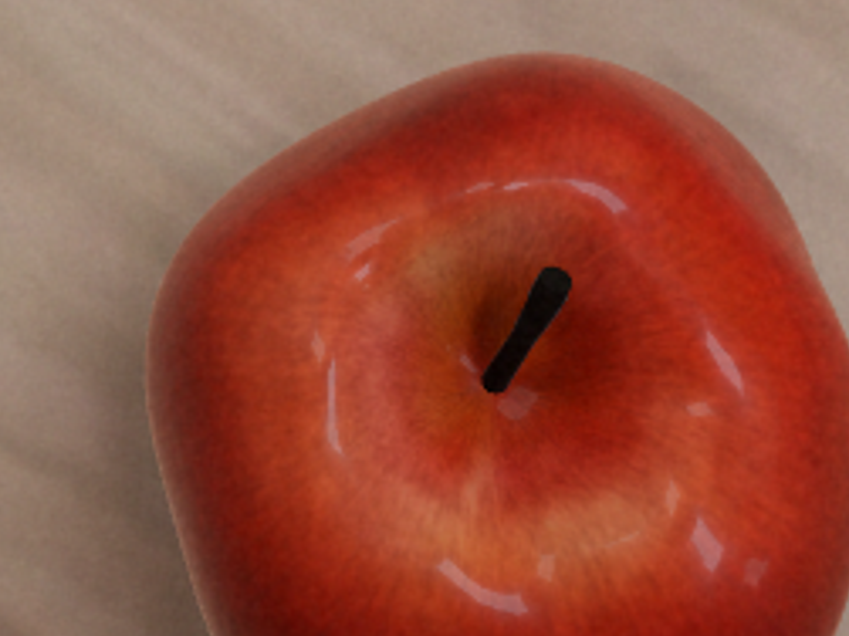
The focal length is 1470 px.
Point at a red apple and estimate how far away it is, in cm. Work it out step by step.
Position in the image: (553, 495)
Endpoints: (177, 534), (848, 342)
Size in the image = √((848 − 177)² + (534 − 342)²) = 698 px
Physical size ≈ 6.2 cm
Depth = focal length × physical size ÷ size in the image = 1470 × 6.2 ÷ 698 = 13.1 cm
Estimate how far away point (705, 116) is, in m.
0.14
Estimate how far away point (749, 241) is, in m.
0.13
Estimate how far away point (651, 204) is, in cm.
12.6
